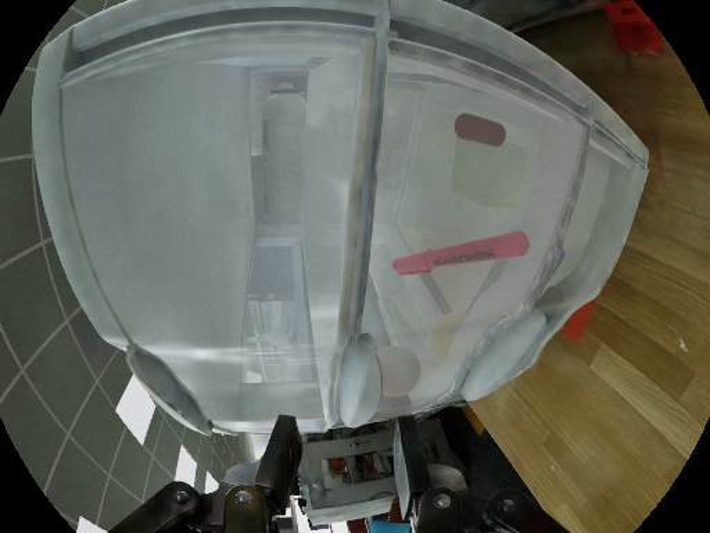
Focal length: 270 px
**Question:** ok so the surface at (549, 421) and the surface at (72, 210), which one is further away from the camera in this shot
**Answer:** The surface at (549, 421).

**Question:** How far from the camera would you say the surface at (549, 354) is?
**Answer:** 0.203 m.

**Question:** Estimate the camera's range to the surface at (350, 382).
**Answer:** 0.098 m.

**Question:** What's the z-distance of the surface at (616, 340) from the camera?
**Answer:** 0.132 m.

